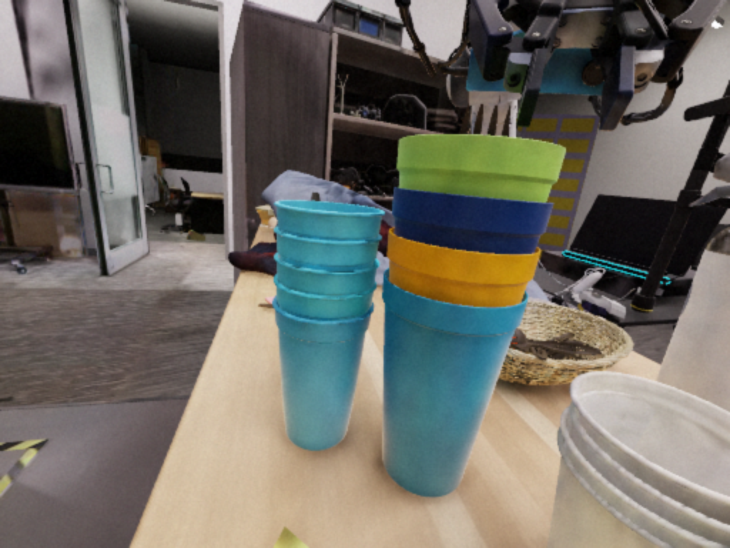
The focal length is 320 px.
* **the orange cup seen at column 428, row 278 distance from lens:** 17.3cm
* **the green cup seen at column 472, row 157 distance from lens:** 14.8cm
* **pixel column 361, row 475 distance from lens:** 23.5cm
* **pixel column 354, row 12 distance from lens:** 156.0cm
